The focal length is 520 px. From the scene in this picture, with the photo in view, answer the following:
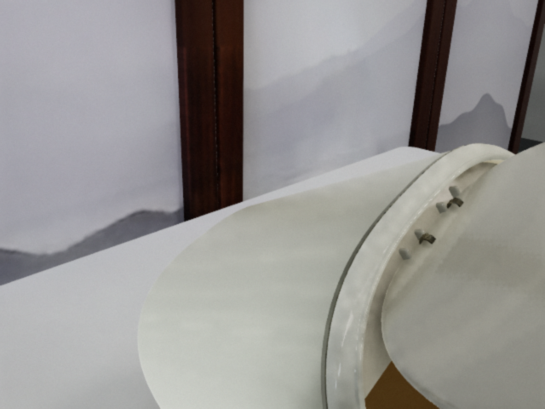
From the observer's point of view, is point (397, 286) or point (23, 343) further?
point (23, 343)

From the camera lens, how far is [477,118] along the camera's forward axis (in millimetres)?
1170

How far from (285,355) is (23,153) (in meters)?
0.419

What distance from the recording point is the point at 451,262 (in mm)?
128

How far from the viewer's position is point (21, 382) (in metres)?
0.314

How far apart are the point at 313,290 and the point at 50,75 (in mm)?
421

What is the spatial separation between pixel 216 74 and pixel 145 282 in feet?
0.907

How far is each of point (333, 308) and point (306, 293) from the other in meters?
0.013

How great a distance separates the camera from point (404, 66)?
2.926 ft

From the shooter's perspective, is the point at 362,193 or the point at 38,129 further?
the point at 38,129

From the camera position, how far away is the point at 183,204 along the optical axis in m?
0.628

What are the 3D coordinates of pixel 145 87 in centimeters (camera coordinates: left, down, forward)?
(13.3, -12.2, 54.5)

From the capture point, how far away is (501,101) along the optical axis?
1.242 metres

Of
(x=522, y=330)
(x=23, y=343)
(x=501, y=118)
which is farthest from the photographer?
(x=501, y=118)

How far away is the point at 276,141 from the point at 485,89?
26.23 inches

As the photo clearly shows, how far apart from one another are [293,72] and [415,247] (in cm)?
58.8

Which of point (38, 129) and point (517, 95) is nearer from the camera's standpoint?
point (38, 129)

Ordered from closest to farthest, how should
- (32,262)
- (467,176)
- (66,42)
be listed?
(467,176), (66,42), (32,262)

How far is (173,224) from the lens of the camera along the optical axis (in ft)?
2.054

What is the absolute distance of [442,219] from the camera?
0.148 meters

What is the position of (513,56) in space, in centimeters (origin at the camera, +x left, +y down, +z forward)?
(-56.3, -34.4, 121.9)

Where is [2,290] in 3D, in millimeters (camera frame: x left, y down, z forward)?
(209, 67, 406)

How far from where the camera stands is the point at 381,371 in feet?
0.425
